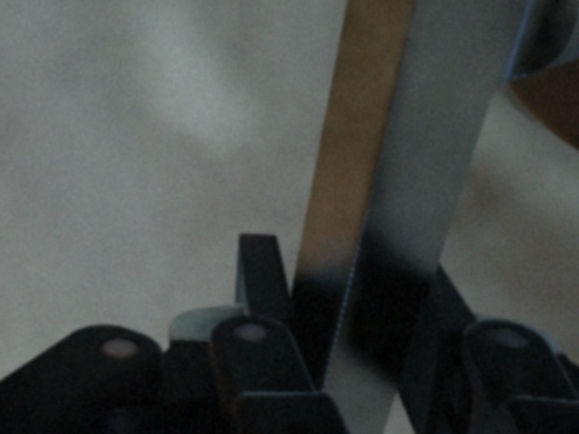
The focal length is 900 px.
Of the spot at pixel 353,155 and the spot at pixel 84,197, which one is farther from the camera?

The spot at pixel 84,197.

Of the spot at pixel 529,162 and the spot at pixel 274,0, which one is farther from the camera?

The spot at pixel 274,0.

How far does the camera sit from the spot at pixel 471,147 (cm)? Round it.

13 cm.

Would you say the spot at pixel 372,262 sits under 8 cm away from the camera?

No.

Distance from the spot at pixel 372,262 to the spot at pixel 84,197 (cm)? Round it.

26 cm.

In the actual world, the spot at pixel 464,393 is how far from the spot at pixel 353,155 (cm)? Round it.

4 cm.

